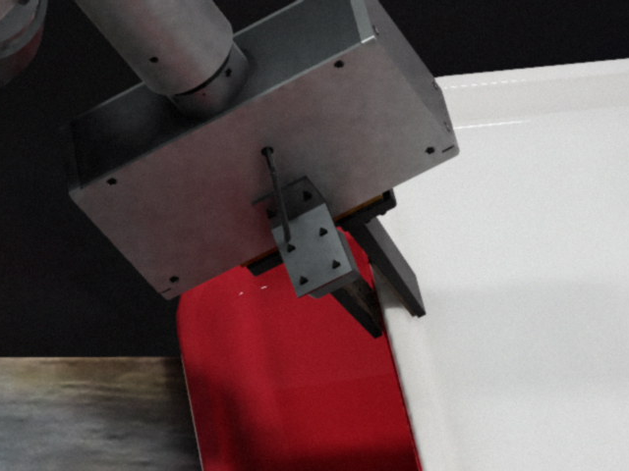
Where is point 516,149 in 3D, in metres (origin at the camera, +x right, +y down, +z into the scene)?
(0.100, -0.042, 1.394)

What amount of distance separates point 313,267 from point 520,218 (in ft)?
0.590

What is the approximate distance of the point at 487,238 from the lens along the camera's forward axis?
1.351 meters

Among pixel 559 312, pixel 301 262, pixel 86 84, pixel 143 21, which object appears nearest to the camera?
pixel 143 21

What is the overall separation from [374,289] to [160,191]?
0.153m

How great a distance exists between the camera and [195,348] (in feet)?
4.624

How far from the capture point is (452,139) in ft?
3.976

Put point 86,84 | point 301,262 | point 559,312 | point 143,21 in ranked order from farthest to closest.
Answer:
1. point 86,84
2. point 559,312
3. point 301,262
4. point 143,21

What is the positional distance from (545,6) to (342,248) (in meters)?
1.678

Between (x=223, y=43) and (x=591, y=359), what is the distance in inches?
9.99

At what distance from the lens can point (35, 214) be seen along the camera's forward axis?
2631mm

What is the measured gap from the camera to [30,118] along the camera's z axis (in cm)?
272.5

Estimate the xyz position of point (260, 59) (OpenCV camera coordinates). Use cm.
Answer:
(-2.2, -7.4, 118.4)

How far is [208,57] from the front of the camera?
115.6 centimetres

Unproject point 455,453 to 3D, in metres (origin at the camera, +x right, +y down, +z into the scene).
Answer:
(0.062, 0.097, 1.251)

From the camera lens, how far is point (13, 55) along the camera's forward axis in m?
1.239

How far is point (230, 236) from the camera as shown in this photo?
122.7cm

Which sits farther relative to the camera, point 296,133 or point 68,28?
point 68,28

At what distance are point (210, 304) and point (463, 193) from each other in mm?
155

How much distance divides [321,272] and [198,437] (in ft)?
0.617

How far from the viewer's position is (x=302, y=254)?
121.6cm

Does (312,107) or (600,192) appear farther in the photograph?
(600,192)

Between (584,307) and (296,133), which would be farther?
(584,307)
